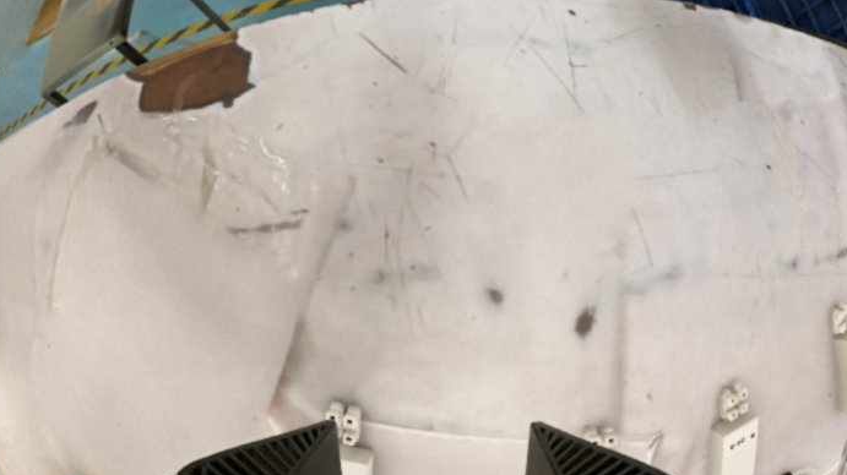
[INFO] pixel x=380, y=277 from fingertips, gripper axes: Left by 4 cm; up by 5 cm; forward by 10 cm
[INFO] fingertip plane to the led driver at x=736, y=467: 8 cm
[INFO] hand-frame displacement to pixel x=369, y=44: Left by 5 cm; up by 19 cm; forward by 10 cm
